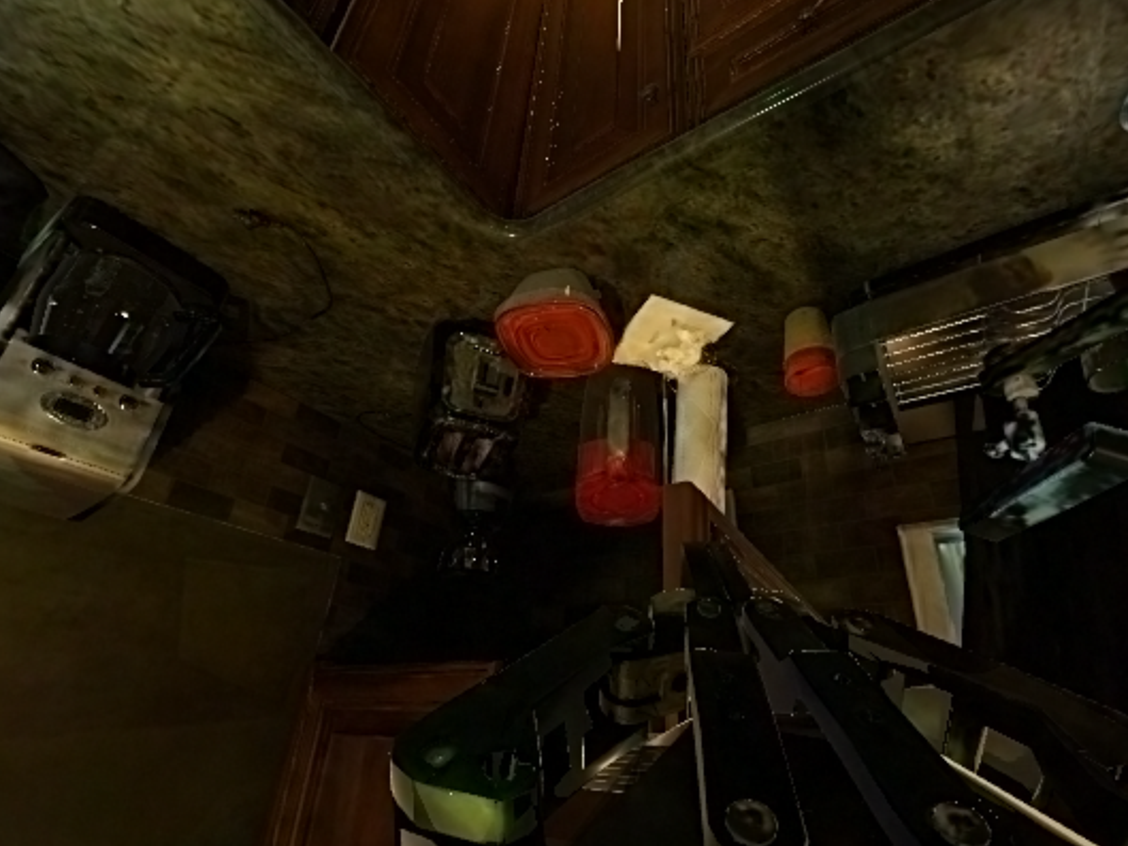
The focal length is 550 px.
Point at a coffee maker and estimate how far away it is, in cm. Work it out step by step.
Position in the image: (103, 316)
Endpoints: (102, 376), (147, 273)
Apparent size = √((147 - 102)² + (376 - 273)²) = 112 px
Physical size ≈ 15.6 cm
Distance = focal length · physical size / apparent size = 550 · 15.6 / 112 = 76.6 cm
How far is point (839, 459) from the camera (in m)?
1.024
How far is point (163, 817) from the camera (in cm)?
82.8
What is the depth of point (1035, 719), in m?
0.091
